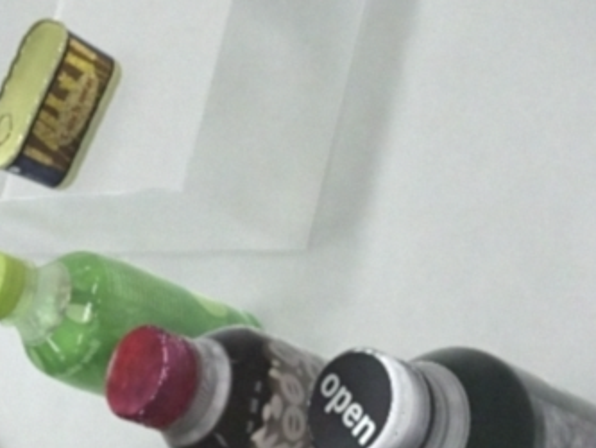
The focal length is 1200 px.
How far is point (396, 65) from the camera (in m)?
0.598
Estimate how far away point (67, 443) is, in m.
0.706
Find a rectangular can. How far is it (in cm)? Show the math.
Pixel: (51, 63)
Endpoints: (18, 176), (81, 37)
Apparent size = sqrt((81 - 18)^2 + (176 - 37)^2) = 153 px
Actual size: about 9.7 cm
Depth = focal length * actual size / apparent size = 1200 * 9.7 / 153 = 76.1 cm
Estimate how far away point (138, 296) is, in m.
0.543
